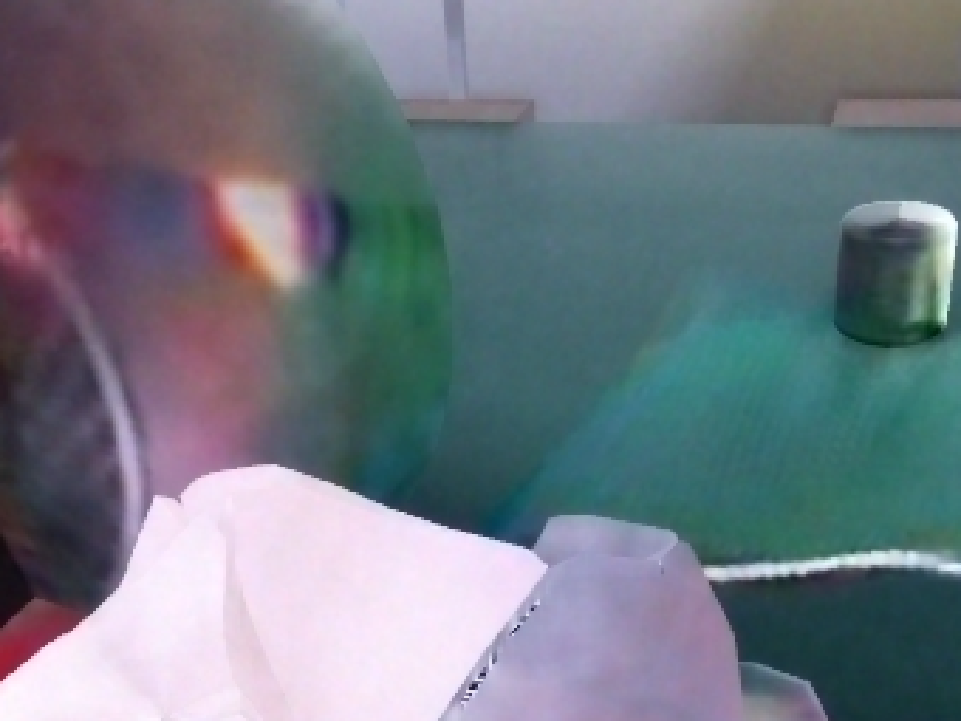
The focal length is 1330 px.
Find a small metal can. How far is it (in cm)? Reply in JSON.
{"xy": [908, 255], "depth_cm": 61.5}
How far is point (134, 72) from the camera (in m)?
0.29
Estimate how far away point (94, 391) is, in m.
0.33
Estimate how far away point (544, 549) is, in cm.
14.4
